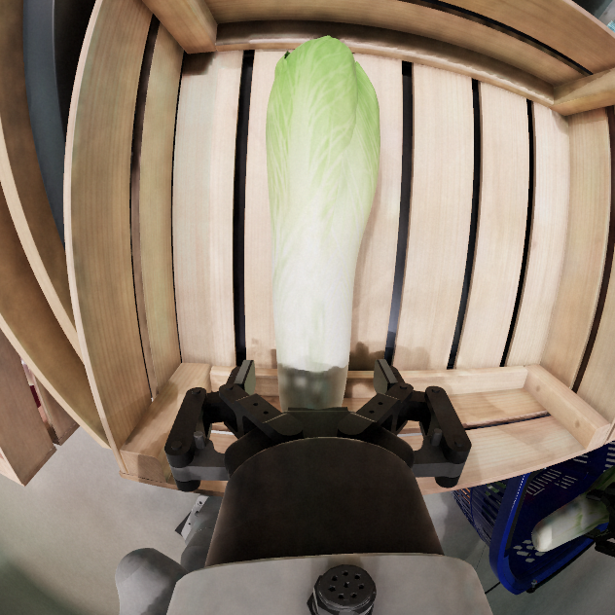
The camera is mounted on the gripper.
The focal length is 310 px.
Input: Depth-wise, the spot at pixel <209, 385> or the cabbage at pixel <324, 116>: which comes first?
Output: the cabbage at pixel <324, 116>
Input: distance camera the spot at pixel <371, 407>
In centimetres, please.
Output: I'd say 14.2 centimetres.
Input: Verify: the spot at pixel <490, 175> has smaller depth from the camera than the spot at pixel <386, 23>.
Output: no
